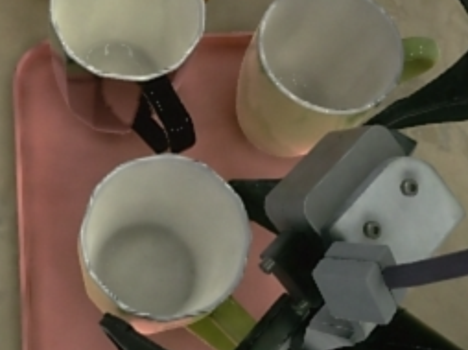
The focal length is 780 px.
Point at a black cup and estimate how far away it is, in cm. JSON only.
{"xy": [117, 26], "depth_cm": 50.5}
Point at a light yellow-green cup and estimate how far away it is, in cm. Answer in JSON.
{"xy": [157, 249], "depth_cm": 48.3}
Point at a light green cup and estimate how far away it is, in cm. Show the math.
Location: (327, 28)
Edges: (237, 120), (384, 10)
Apparent size = sqrt((384 - 237)^2 + (120 - 10)^2) = 184 px
Actual size: about 11.0 cm
Depth = focal length * actual size / apparent size = 780 * 11.0 / 184 = 46.6 cm
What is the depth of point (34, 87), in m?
0.520
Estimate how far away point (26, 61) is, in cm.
51.4
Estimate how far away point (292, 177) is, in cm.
25.6
